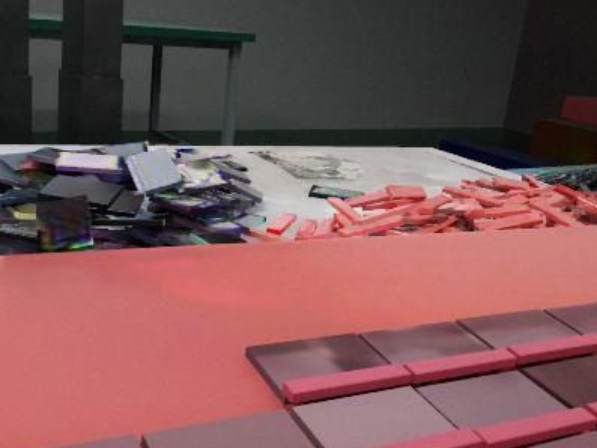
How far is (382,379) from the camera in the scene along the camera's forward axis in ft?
0.507

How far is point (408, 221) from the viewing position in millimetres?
324

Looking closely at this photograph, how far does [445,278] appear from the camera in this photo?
223 millimetres

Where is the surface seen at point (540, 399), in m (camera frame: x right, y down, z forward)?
(0.053, 0.039, 0.162)

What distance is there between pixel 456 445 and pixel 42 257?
0.393ft

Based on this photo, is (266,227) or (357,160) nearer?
(266,227)

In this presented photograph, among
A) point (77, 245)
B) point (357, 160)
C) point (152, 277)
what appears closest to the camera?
point (152, 277)

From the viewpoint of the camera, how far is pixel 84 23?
0.677 meters

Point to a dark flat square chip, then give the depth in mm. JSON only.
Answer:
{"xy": [50, 191], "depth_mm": 277}

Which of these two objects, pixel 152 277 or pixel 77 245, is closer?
pixel 152 277

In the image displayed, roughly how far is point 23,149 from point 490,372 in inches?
13.45

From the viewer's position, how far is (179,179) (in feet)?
0.984

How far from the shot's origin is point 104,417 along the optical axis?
134 mm

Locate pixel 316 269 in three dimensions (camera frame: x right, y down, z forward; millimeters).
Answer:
(5, 14, 214)

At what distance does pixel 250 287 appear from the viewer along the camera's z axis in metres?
0.196

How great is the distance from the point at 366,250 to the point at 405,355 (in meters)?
0.069

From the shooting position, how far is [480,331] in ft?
0.617
